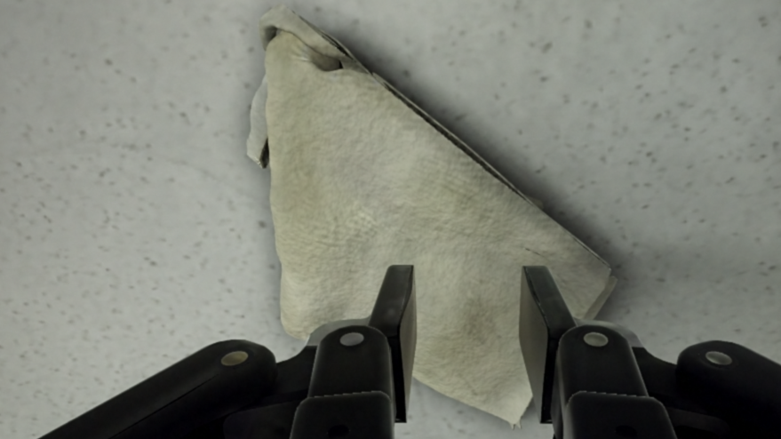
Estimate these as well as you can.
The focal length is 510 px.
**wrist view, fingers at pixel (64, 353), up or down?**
down

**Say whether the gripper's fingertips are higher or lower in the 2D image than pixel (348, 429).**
higher

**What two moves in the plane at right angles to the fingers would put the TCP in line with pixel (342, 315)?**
left 0.047 metres / down 0.033 metres

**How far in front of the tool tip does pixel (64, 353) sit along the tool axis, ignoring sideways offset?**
about 0.069 metres

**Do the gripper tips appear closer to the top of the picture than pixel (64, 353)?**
yes

